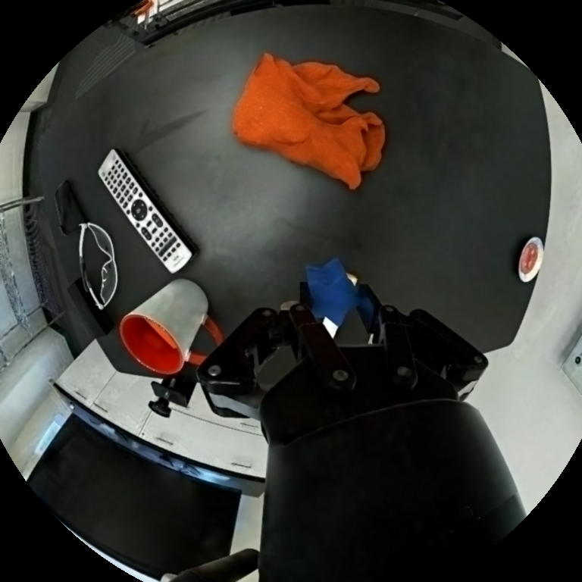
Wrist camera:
Operator: What distance is the spot at 356,349 from the camera at?
Robot: Approximately 3.8 in
Operator: At what distance from the camera does the white remote control at pixel 147,206 appear?
Robot: Approximately 9.1 in
Operator: How much distance separates the camera from the orange cloth at pixel 293,118?
Robot: Approximately 6.8 in
Operator: Depth estimate for the black table clamp at pixel 162,390, please.
Robot: Approximately 14.6 in
